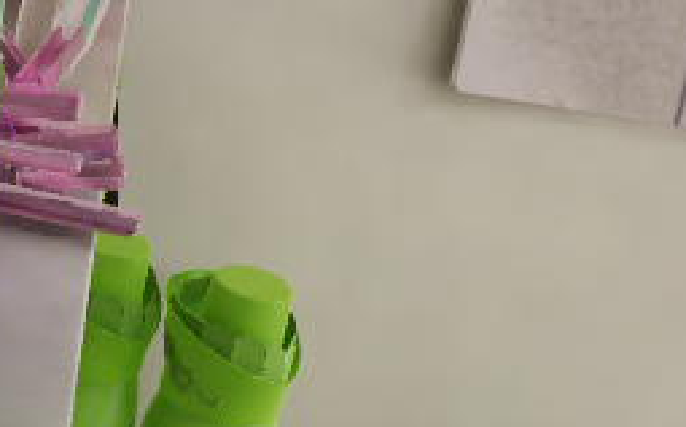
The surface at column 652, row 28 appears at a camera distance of 1.44 m.
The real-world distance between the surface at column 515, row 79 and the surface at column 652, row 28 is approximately 0.07 m.
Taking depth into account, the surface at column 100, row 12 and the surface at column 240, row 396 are 0.24 m apart.
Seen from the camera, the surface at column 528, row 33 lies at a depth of 1.44 m.
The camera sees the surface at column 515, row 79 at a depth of 1.45 m.
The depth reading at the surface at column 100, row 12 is 1.09 m.
